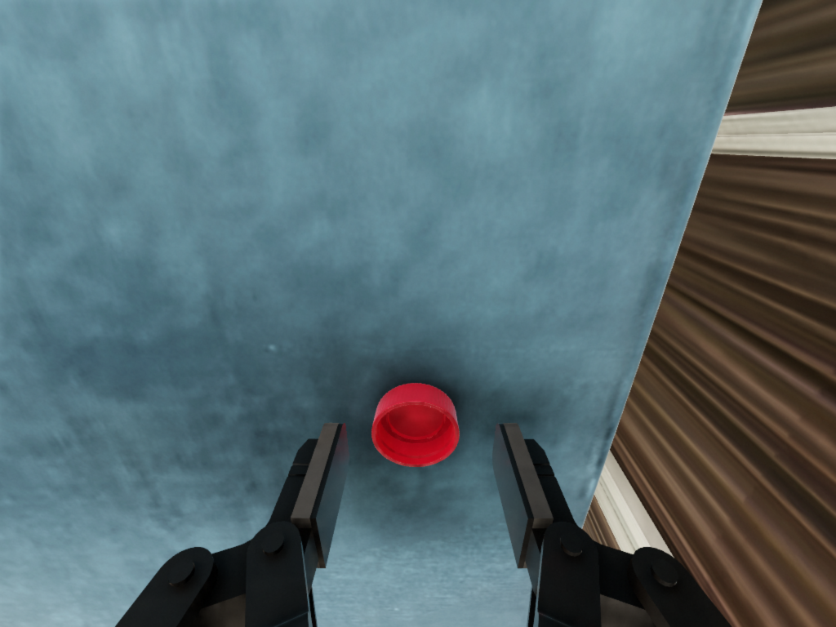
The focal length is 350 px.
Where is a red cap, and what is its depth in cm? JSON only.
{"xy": [416, 410], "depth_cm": 13.9}
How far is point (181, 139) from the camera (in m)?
0.10
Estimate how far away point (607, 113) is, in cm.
9.6
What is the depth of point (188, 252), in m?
0.12
